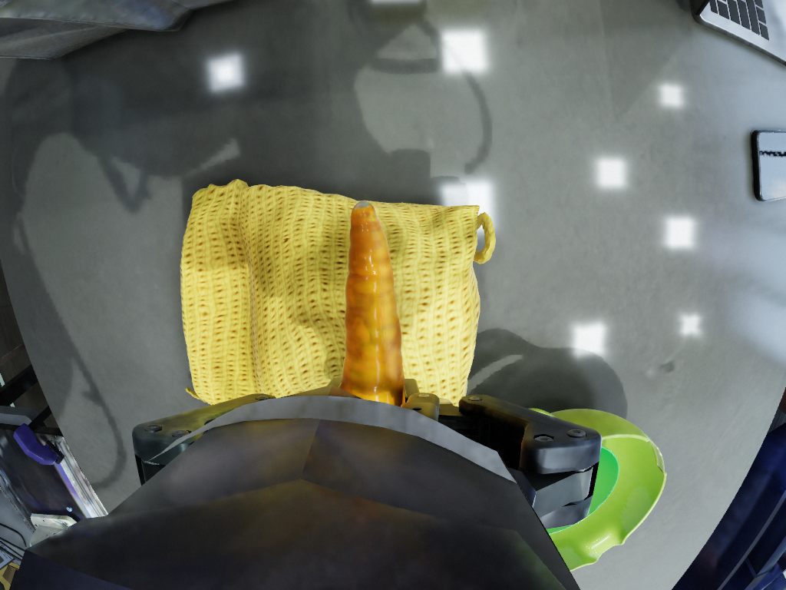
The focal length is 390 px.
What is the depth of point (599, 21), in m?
0.219
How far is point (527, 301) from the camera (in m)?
0.288
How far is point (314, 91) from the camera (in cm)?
23.1
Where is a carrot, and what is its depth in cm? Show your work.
Location: (381, 372)
Endpoints: (345, 302), (396, 304)
Span in pixels = sqrt((396 - 345)^2 + (304 - 302)^2) = 51 px
Real span ≈ 2.2 cm
Depth = focal length * real span / span in pixels = 390 * 2.2 / 51 = 16.8 cm
